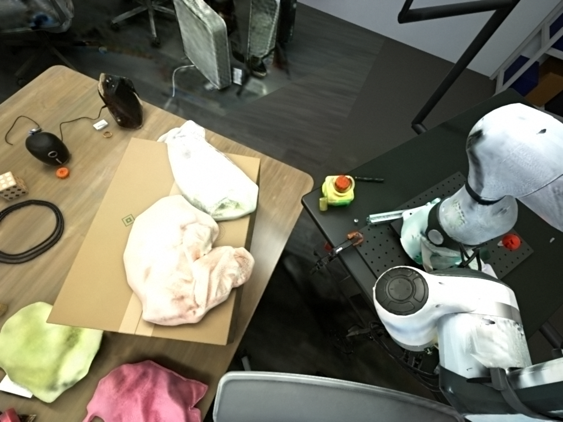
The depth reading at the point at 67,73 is 112.4 centimetres.
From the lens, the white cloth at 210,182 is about 64.1 centimetres away.
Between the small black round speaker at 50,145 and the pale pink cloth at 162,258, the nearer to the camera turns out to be the pale pink cloth.
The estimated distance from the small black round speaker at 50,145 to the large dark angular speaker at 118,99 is 26.1 centimetres.
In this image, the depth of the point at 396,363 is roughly 145.2 centimetres.
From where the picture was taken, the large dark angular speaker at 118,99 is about 94.1 centimetres away.
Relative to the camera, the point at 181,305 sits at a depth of 51.5 centimetres.
